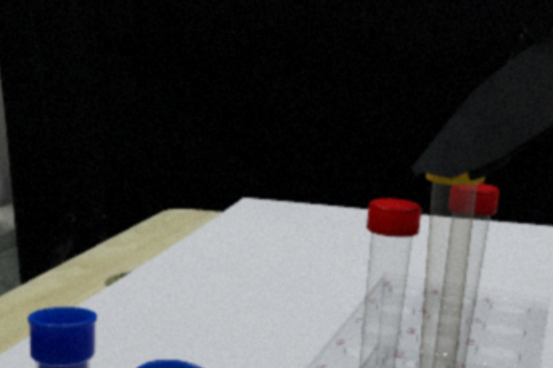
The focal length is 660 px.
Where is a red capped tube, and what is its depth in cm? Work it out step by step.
Location: (383, 254)
Edges: (382, 334), (391, 236)
Size in pixels = sqrt((391 - 382)**2 + (334 - 236)**2) = 98 px
Actual size ~ 4.2 cm
Depth = focal length * actual size / size in pixels = 660 * 4.2 / 98 = 28.3 cm
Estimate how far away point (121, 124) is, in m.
1.74
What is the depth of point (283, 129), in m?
1.58
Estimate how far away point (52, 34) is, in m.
1.53
